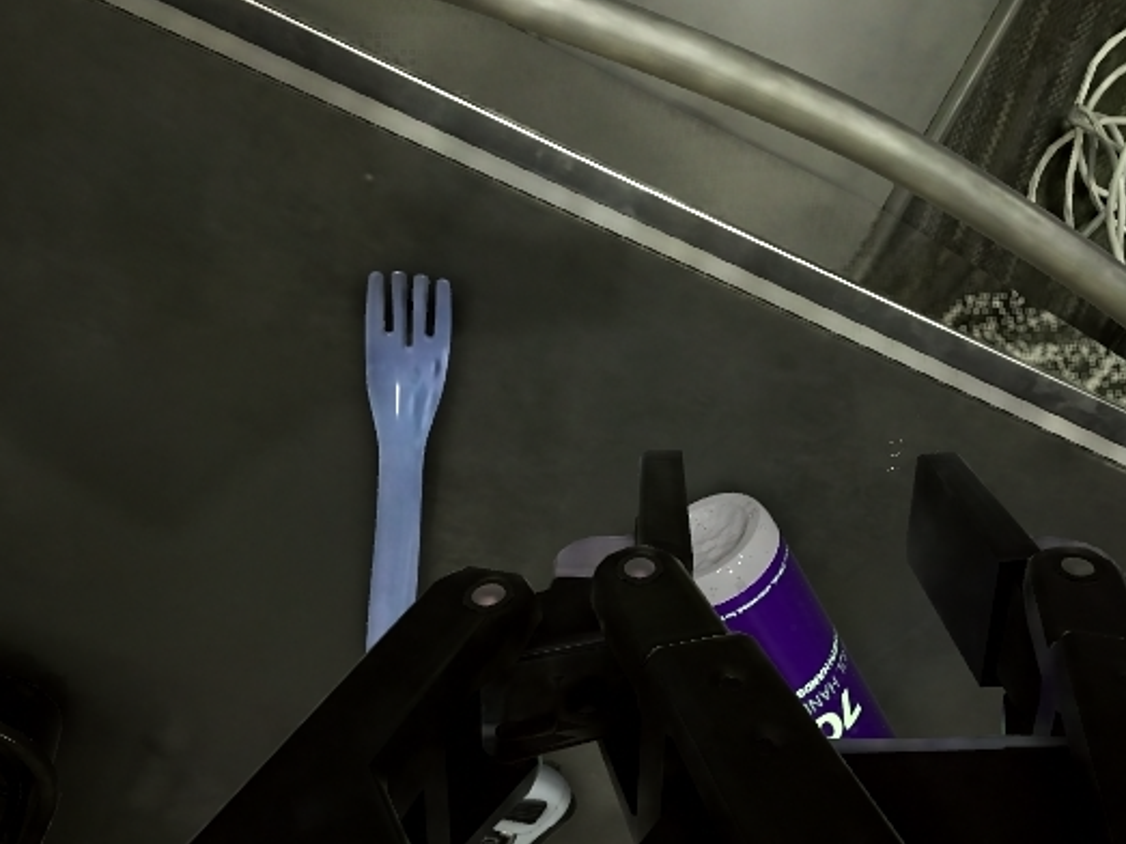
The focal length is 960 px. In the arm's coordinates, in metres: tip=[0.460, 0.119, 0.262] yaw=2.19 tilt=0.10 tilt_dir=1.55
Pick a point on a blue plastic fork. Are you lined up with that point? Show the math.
Blue plastic fork: pixel (395, 386)
Spot straight below the gripper: (656, 222)
Offset right in the picture ≈ -0.092 m
Offset up in the picture ≈ -0.043 m
Picture right, in the arm's axes = (cos(yaw), sin(yaw)) = (cos(2.19), sin(2.19)) = (-0.580, 0.814)
Picture up, in the arm's axes = (-sin(yaw), cos(yaw)) = (-0.814, -0.580)
Move = offset right · picture right + offset up · picture up = -0.092 · (-0.580, 0.814) + (-0.043) · (-0.814, -0.580) = (0.088, -0.050) m
New position = tip + move = (0.460, 0.119) + (0.088, -0.050) = (0.548, 0.069) m
Length of the move = √(0.088² + (-0.050)²) = 0.101 m
Lined up (within 0.02 m)? 0.101 ≥ 0.02, so no
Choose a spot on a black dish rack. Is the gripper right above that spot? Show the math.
Black dish rack: pixel (13, 799)
Spot straight below the gripper: (656, 222)
Offset right in the picture ≈ -0.218 m
Offset up in the picture ≈ -0.164 m
Picture right, in the arm's axes = (cos(yaw), sin(yaw)) = (cos(2.19), sin(2.19)) = (-0.580, 0.814)
Picture up, in the arm's axes = (-sin(yaw), cos(yaw)) = (-0.814, -0.580)
Move = offset right · picture right + offset up · picture up = -0.218 · (-0.580, 0.814) + (-0.164) · (-0.814, -0.580) = (0.260, -0.082) m
New position = tip + move = (0.460, 0.119) + (0.260, -0.082) = (0.720, 0.037) m
Length of the move = √(0.260² + (-0.082)²) = 0.273 m
Lined up (within 0.02 m)? 0.273 ≥ 0.02, so no
